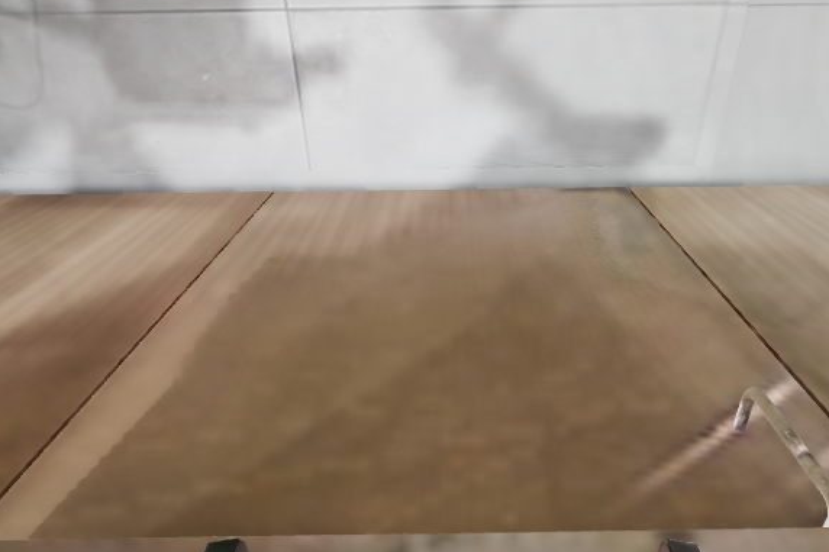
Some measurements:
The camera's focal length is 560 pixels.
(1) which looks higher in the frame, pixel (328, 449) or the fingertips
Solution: pixel (328, 449)
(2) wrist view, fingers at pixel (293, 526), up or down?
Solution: down
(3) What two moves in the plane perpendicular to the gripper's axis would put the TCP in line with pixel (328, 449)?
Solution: 8.1 cm to the left; 14.3 cm down
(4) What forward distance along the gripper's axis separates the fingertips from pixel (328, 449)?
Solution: 17.4 cm
